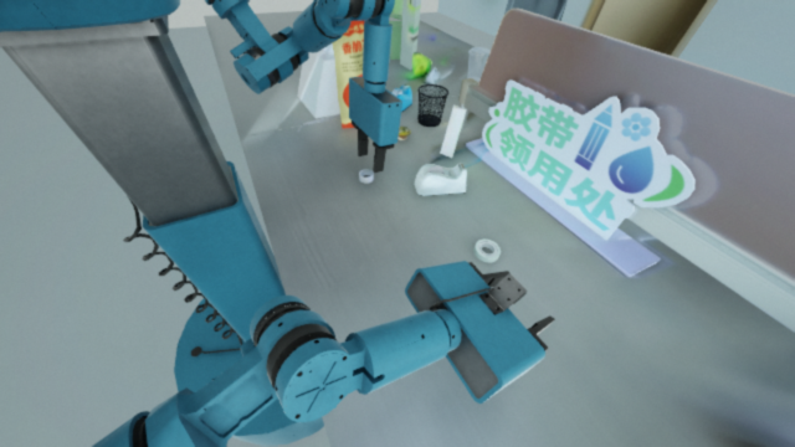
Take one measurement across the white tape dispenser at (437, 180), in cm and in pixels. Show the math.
True size ~ 11.9 cm
Edges: (414, 180), (466, 180)
Apparent size = 466 - 414 = 52 px
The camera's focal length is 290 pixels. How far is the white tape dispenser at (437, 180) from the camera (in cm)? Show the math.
Distance = focal length * true size / apparent size = 290 * 11.9 / 52 = 66.4 cm
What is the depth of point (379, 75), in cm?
52.1
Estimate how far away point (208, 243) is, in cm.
49.7
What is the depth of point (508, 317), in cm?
32.5
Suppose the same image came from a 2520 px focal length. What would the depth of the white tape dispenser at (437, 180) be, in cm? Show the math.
Distance = focal length * true size / apparent size = 2520 * 11.9 / 52 = 576.7 cm
